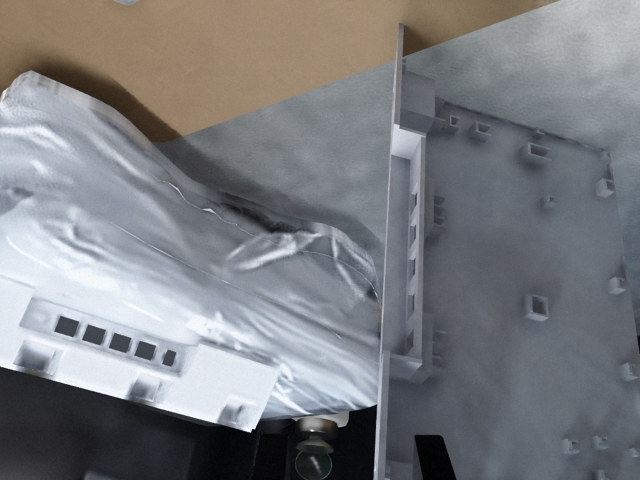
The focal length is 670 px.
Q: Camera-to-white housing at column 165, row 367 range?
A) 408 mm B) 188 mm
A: A)
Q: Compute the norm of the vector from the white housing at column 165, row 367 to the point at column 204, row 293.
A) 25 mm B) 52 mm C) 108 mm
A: B)
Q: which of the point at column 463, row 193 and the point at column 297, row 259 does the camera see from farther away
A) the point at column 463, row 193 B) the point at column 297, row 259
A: B)
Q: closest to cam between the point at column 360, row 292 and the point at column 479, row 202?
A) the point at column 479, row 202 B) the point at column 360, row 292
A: A)
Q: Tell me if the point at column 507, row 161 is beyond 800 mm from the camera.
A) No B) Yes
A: A)
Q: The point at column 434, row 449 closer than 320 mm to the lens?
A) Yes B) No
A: A)
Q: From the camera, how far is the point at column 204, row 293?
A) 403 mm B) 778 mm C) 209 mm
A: A)
